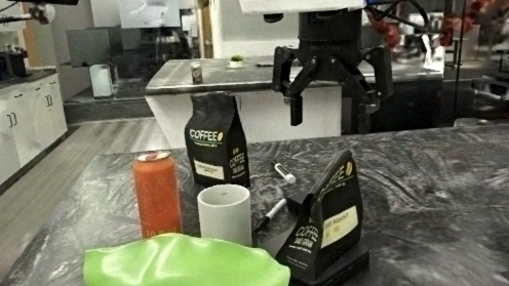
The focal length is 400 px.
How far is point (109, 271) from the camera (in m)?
0.296
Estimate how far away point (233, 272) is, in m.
0.287
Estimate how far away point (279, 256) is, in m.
0.546
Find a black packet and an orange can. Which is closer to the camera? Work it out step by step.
Black packet: at (318, 223), depth ≈ 50.0 cm
Orange can: at (158, 218), depth ≈ 62.1 cm
Compare the depths: 50.0 < 62.1
Closer: black packet
